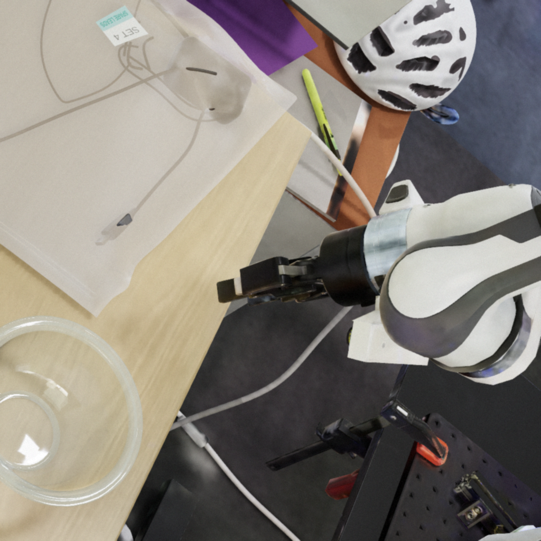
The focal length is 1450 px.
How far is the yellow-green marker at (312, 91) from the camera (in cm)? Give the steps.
Physical size ≈ 8.2 cm
Opposite edges: (304, 69), (323, 123)
Apparent size = √((323 - 304)² + (123 - 69)²) = 57 px
Distance = focal length · physical size / apparent size = 1450 · 8.2 / 57 = 208.6 cm
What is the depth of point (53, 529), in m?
1.354
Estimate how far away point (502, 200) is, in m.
1.312
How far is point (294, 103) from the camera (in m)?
1.955
